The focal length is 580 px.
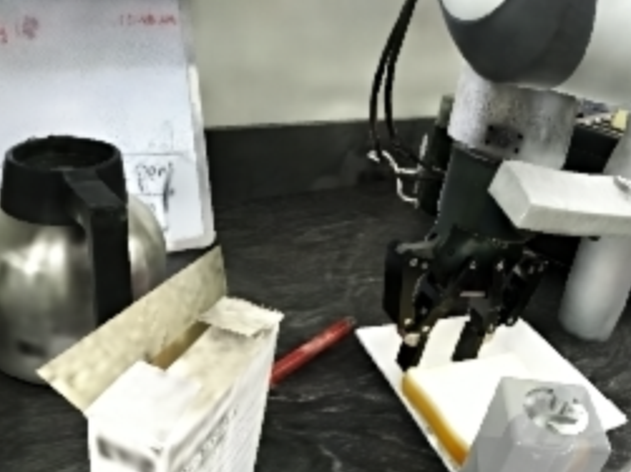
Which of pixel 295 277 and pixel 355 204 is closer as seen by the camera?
pixel 295 277

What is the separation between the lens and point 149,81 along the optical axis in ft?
1.98

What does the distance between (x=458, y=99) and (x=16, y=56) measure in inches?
16.80

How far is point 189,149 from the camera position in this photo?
638mm

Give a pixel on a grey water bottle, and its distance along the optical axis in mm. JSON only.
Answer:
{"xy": [592, 284], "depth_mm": 550}

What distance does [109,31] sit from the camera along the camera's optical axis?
1.877 feet

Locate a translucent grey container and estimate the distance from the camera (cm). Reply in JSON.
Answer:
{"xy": [559, 443], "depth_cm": 20.8}

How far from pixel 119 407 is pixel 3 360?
0.27 meters

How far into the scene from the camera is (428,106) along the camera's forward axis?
3.310 ft

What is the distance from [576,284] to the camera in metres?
0.57

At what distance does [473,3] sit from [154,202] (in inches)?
17.93

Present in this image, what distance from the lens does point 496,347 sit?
1.761 ft

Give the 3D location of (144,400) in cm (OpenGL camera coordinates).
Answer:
(-5.4, -5.4, -17.9)

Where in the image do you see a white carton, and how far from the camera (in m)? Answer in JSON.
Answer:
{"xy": [147, 395], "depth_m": 0.181}

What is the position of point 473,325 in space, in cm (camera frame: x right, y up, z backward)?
(12.8, -7.2, -45.8)

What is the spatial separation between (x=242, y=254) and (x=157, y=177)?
131mm

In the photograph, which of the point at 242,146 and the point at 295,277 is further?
the point at 242,146

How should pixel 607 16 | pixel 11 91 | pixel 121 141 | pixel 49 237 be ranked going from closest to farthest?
pixel 607 16
pixel 49 237
pixel 11 91
pixel 121 141

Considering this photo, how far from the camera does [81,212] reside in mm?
336

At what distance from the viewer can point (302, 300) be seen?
586mm
